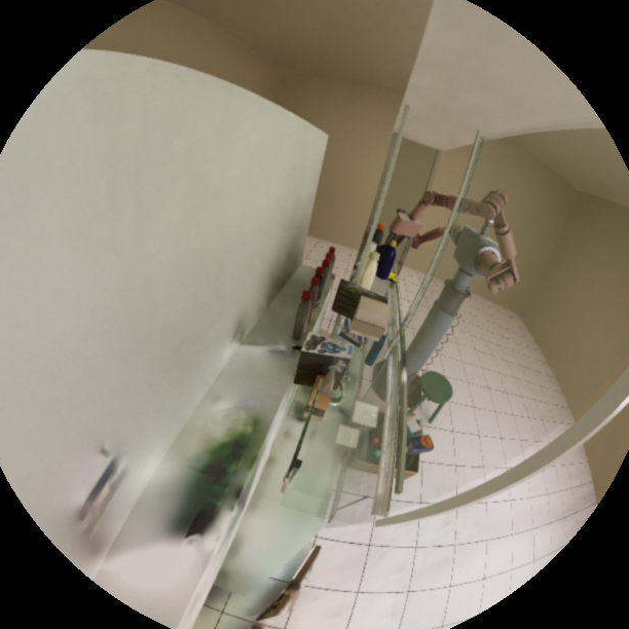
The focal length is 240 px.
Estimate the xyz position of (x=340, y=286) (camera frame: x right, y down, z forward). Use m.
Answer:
(0.099, -0.107, 0.896)

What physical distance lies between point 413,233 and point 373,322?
22.05 inches

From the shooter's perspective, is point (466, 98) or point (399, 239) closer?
point (466, 98)

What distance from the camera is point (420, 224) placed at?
3.229 feet

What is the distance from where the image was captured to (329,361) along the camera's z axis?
0.963 metres

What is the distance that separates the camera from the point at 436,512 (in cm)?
30.7

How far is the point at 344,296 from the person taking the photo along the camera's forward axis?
89.7 cm

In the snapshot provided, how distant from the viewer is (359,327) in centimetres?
81.3

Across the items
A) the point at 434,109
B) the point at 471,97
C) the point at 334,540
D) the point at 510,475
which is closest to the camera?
the point at 510,475

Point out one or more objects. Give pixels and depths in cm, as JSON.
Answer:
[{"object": "bottle", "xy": [301, 309], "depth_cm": 108.6}]

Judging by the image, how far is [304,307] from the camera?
1082 millimetres

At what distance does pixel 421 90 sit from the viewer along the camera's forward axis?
0.379 meters

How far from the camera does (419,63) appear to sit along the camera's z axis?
0.807ft

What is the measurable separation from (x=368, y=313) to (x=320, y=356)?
28.3 centimetres

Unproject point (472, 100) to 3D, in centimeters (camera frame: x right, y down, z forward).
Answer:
(37.1, -49.3, 30.6)

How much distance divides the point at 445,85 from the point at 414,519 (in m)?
0.958

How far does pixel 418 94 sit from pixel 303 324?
1028mm

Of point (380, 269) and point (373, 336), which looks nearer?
point (373, 336)
